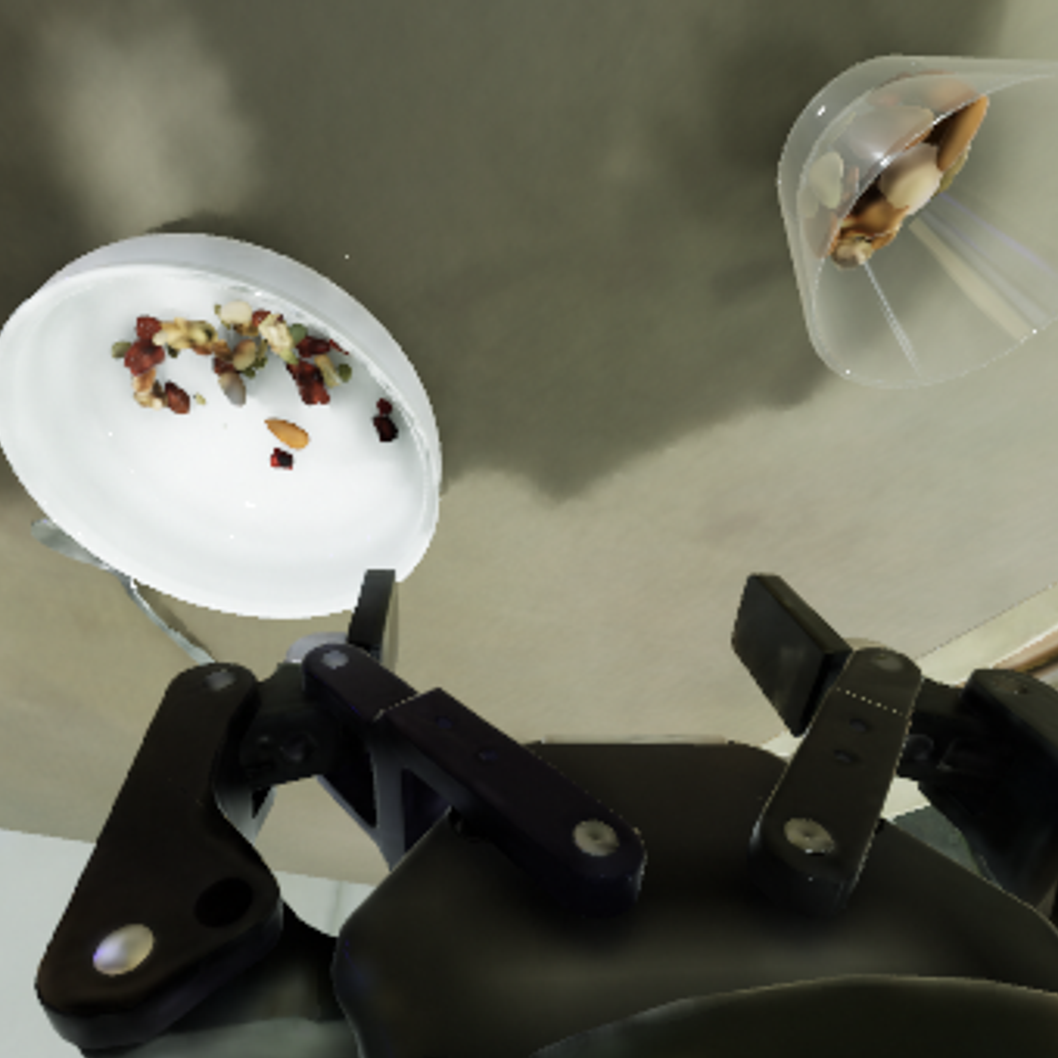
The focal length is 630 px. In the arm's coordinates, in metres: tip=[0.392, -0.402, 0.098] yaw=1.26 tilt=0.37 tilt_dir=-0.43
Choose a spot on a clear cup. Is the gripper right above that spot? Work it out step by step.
Clear cup: pixel (1031, 216)
Where the gripper would land: (539, 316)
Offset right in the image ≈ 0.131 m
Offset up in the image ≈ 0.062 m
Image right, in the arm's axes = (cos(yaw), sin(yaw)) = (cos(1.26), sin(1.26)) = (0.306, 0.952)
Image up, in the arm's axes = (-sin(yaw), cos(yaw)) = (-0.952, 0.306)
Move = offset right · image right + offset up · image up = 0.131 · (0.306, 0.952) + 0.062 · (-0.952, 0.306) = (-0.019, 0.144) m
Goal = tip + move = (0.392, -0.402) + (-0.019, 0.144) = (0.373, -0.258) m
Length of the move = √((-0.019)² + 0.144²) = 0.145 m
Lined up (within 0.02 m)? 0.145 ≥ 0.02, so no
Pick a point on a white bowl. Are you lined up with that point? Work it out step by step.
White bowl: pixel (57, 368)
Where the gripper would land: (539, 316)
Offset right in the image ≈ -0.186 m
Offset up in the image ≈ -0.012 m
Image right, in the arm's axes = (cos(yaw), sin(yaw)) = (cos(1.26), sin(1.26)) = (0.306, 0.952)
Image up, in the arm's axes = (-sin(yaw), cos(yaw)) = (-0.952, 0.306)
Move = offset right · image right + offset up · image up = -0.186 · (0.306, 0.952) + (-0.012) · (-0.952, 0.306) = (-0.045, -0.181) m
Goal = tip + move = (0.392, -0.402) + (-0.045, -0.181) = (0.347, -0.583) m
Length of the move = √((-0.045)² + (-0.181)²) = 0.187 m
Lined up (within 0.02 m)? 0.187 ≥ 0.02, so no
